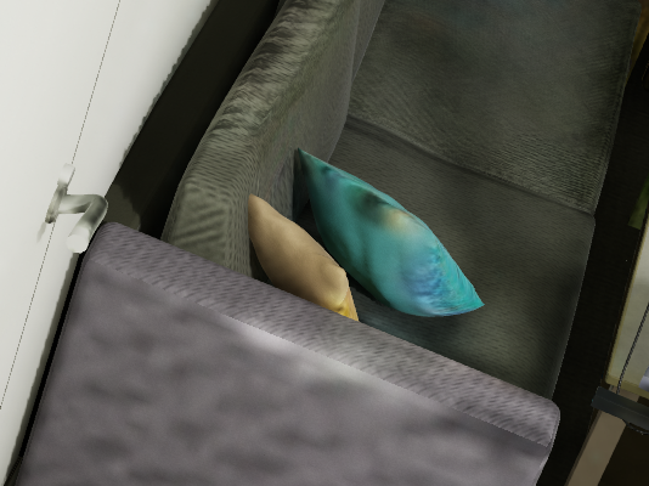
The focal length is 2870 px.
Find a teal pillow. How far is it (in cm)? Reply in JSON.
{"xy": [373, 248], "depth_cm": 463.4}
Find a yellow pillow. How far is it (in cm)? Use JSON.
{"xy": [291, 250], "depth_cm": 443.8}
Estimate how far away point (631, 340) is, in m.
4.921
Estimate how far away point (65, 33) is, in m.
3.399
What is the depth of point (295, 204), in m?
4.855
